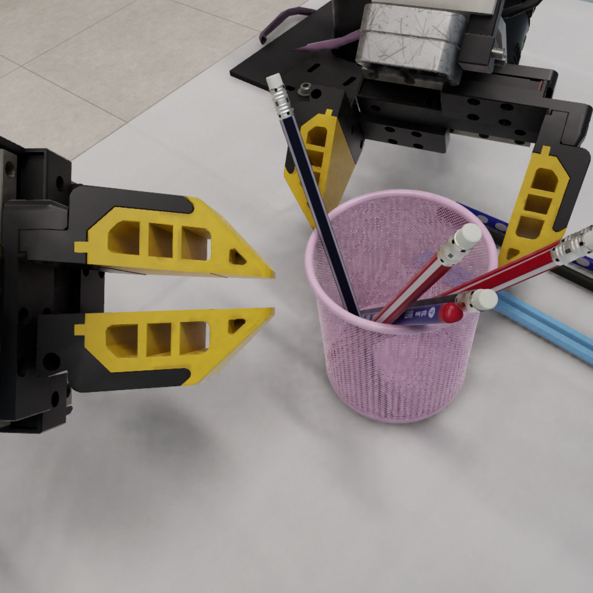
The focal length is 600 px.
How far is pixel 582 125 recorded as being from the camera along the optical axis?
10.96 inches

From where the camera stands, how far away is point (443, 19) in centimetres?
23.8

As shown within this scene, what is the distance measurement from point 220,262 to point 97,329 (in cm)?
4.5

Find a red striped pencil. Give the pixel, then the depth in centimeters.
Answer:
[556,257], 21.4 centimeters

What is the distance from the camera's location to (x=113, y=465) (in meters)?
0.334

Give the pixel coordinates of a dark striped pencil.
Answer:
[312,190]

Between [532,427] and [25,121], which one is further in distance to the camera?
[25,121]

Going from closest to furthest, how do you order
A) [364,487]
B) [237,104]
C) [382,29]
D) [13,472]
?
[382,29], [364,487], [13,472], [237,104]

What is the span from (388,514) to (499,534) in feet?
0.174

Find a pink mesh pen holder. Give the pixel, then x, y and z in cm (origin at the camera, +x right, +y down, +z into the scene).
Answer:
(417, 389), at (6.0, 4.6, 30.1)

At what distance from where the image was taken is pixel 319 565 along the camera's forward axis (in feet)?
0.954

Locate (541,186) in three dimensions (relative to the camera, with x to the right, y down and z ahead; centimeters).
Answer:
(12.3, -5.5, 30.5)

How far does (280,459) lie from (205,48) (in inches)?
77.88

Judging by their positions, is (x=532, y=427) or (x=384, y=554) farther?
(x=532, y=427)

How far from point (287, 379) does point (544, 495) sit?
0.485 feet

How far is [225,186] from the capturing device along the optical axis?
0.468 metres

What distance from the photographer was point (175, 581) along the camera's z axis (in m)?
0.293

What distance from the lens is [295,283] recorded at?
40.1cm

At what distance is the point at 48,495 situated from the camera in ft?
1.073

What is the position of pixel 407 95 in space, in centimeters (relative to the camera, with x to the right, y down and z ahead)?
(6.1, -11.1, 33.4)
